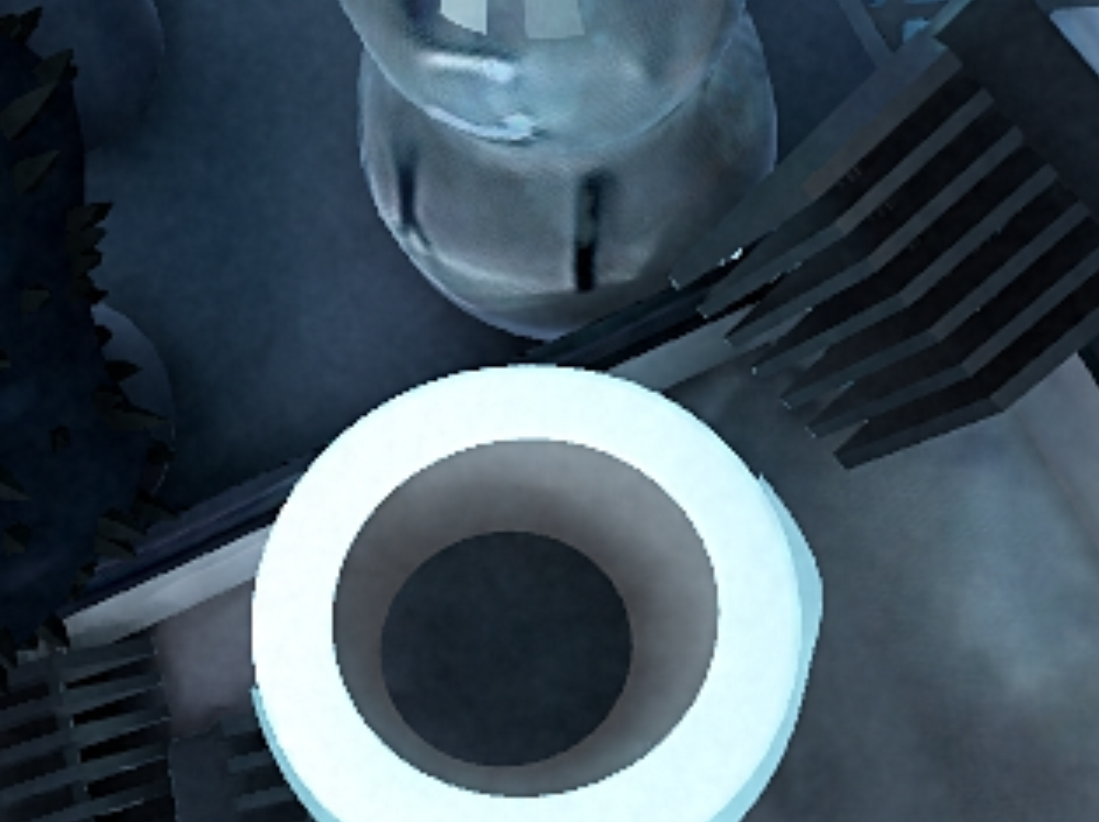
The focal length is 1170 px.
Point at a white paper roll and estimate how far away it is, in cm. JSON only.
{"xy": [642, 508], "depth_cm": 16.6}
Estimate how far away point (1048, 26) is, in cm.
17.8
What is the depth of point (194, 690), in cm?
22.9
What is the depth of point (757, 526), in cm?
14.6
